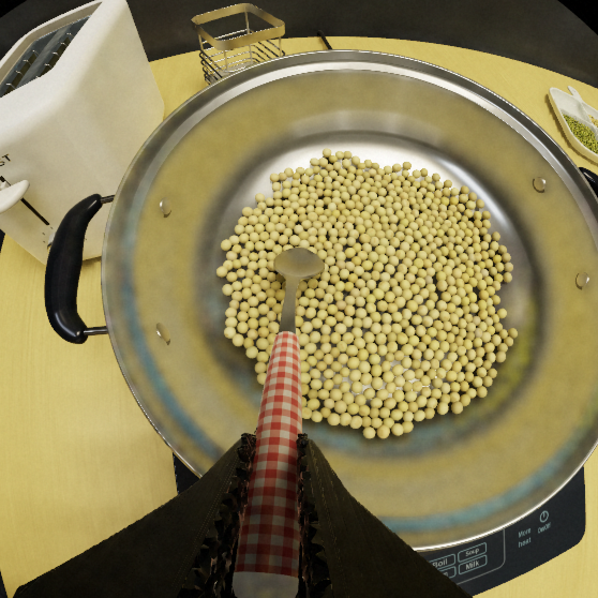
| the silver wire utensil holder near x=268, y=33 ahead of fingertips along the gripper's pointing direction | 0.248 m |
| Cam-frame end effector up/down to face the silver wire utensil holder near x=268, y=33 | Up |
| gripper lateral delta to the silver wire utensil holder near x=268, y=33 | 0.021 m left |
